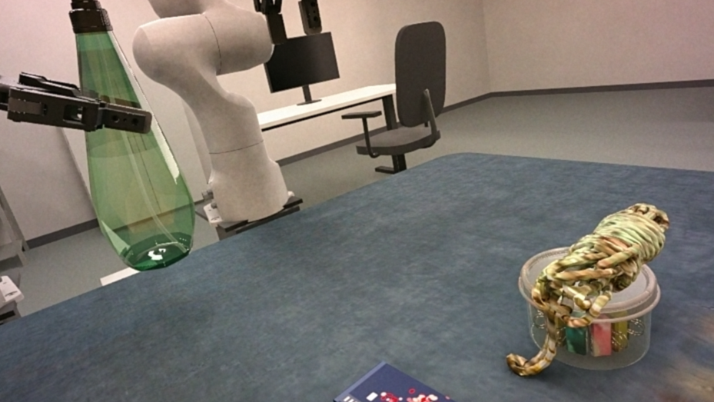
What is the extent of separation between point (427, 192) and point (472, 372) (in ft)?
1.564

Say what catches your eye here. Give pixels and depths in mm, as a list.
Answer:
- green spray bottle [145,181]: 421 mm

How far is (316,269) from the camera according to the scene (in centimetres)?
59.5

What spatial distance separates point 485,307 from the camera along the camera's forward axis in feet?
1.445

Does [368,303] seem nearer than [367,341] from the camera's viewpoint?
No

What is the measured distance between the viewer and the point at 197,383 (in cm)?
41.6

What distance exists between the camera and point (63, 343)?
53.8cm

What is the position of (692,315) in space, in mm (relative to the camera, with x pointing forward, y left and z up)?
(372, -291, -100)

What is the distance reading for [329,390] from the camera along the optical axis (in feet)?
1.223

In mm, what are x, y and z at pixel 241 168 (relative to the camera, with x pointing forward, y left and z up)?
(823, 220, 62)

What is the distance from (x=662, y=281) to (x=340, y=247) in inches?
15.68

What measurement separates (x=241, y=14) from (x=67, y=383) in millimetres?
642

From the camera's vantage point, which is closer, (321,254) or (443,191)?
(321,254)

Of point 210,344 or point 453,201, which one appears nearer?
point 210,344

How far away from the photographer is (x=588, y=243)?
0.324 meters

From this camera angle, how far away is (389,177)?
0.948 metres

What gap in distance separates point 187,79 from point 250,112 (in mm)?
124

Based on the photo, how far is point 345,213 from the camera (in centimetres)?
78.7
